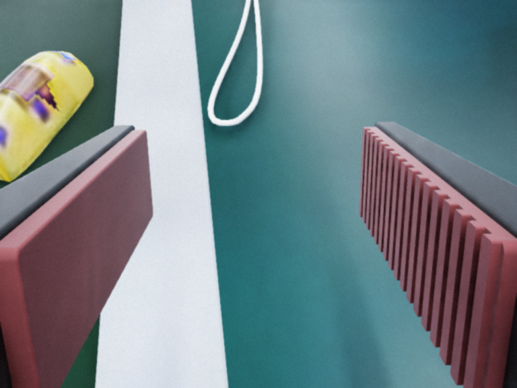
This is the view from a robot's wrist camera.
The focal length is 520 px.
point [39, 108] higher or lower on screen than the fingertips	higher
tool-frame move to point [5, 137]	136 millimeters to the left, then 24 millimeters down, then 162 millimeters forward
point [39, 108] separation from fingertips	220 millimeters
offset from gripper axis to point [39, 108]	124 millimeters to the left, then 11 millimeters down
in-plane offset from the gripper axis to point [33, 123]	127 millimeters to the left, then 19 millimeters down
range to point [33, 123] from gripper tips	219 millimeters
